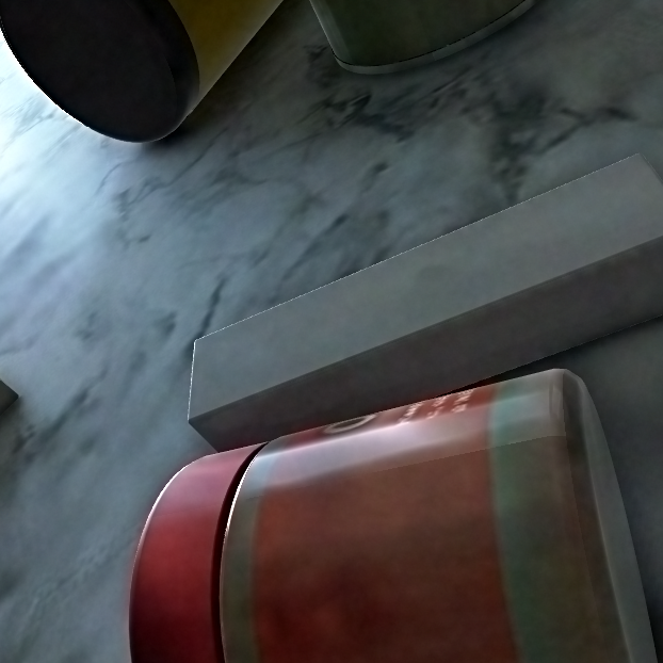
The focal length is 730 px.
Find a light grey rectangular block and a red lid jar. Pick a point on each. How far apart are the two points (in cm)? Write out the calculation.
Light grey rectangular block: at (264, 388), depth ≈ 13.5 cm
Red lid jar: at (514, 569), depth ≈ 6.5 cm
Difference in the image plane ≈ 3.1 cm
Depth difference = 13.5 - 6.5 = 7.0 cm
Total distance = √(difference in the image plane² + depth difference²) = √(3.1² + 7.0²) = 7.7 cm
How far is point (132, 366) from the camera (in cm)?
19.4
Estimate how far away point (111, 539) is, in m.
0.155
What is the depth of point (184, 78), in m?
0.253
